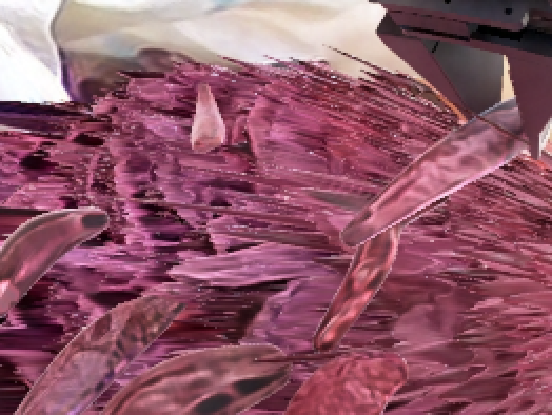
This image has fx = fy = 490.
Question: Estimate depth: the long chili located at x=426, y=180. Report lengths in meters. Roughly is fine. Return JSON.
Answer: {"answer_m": 0.16}

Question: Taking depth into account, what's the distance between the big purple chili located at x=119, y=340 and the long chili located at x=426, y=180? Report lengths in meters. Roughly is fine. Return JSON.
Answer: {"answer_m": 0.15}

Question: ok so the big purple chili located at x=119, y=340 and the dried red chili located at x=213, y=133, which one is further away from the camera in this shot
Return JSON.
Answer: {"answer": "dried red chili"}

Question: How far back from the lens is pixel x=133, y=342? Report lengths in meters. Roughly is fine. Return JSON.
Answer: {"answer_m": 0.21}

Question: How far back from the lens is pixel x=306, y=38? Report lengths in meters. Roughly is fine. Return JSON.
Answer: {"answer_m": 0.41}

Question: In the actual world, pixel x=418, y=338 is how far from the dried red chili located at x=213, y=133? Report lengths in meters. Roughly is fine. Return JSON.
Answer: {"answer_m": 0.16}

